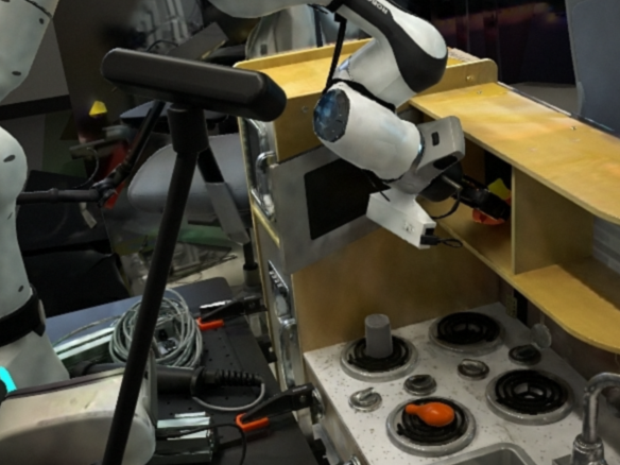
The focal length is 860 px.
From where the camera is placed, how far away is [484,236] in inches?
51.25

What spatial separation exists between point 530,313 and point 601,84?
2.987 ft

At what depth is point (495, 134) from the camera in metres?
1.188

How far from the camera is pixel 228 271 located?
3050 millimetres

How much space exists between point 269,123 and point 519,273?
1.563 ft

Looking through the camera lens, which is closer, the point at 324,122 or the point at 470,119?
the point at 324,122

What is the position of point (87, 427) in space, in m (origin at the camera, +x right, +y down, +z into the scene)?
(-0.231, 0.202, 0.889)

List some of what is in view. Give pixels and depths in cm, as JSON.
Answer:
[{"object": "coiled grey cable", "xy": [194, 346], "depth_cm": 124.1}, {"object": "enabling switch", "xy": [179, 380], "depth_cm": 113.7}, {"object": "orange squash toy", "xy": [443, 415], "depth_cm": 123.6}]

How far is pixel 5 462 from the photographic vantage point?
908mm

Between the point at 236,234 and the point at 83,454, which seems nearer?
the point at 83,454

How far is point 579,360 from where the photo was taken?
1.363 meters

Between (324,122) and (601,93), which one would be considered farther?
(601,93)

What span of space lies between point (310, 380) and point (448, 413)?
0.333 m

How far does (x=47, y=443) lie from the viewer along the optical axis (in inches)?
35.21

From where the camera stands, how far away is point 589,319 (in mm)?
1062

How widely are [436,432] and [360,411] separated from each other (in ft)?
0.457

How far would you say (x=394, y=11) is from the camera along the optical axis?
3.622ft

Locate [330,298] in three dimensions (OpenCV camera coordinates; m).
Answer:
(0.036, 0.115, 1.481)
